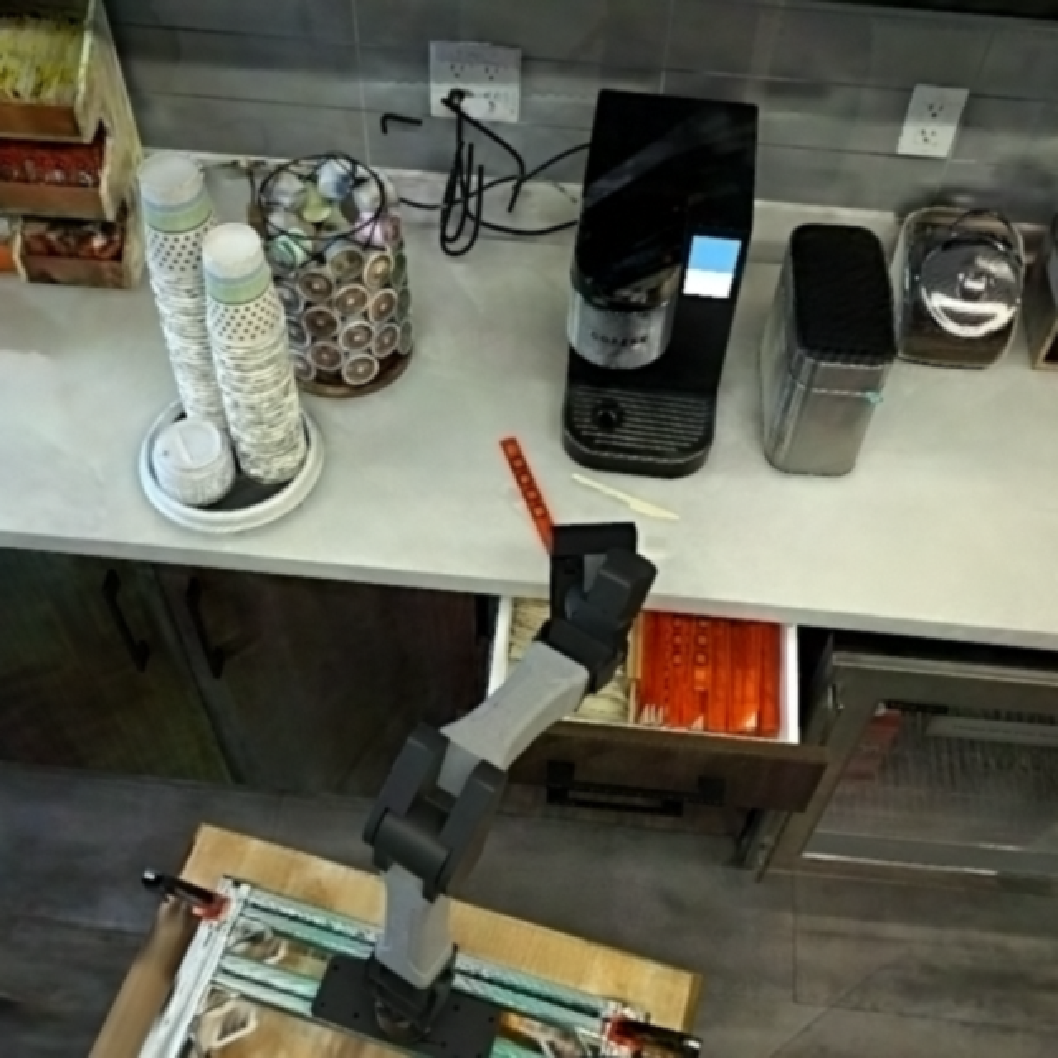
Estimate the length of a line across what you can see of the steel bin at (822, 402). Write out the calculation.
Real span ≈ 32.4 cm
Edge pixels: (798, 474), (859, 226)
Span in pixels = √((859 - 798)² + (474 - 226)²) = 255 px
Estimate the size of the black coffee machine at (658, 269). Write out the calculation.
Real span ≈ 47.4 cm
Edge pixels: (630, 474), (682, 97)
Span in pixels = √((682 - 630)² + (474 - 97)²) = 381 px
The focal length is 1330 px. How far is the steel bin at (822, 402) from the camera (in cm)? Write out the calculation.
Distance from the camera = focal length × real span / span in pixels = 1330 × 32.4 / 255 = 169.0 cm
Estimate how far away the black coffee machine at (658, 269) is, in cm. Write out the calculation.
Distance from the camera = focal length × real span / span in pixels = 1330 × 47.4 / 381 = 165.5 cm
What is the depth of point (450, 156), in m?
1.888
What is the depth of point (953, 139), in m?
1.780
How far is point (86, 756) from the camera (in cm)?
226.7
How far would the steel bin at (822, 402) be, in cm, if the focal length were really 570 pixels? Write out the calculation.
Distance from the camera = focal length × real span / span in pixels = 570 × 32.4 / 255 = 72.4 cm
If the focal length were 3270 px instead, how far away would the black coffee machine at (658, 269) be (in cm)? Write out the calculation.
Distance from the camera = focal length × real span / span in pixels = 3270 × 47.4 / 381 = 406.8 cm
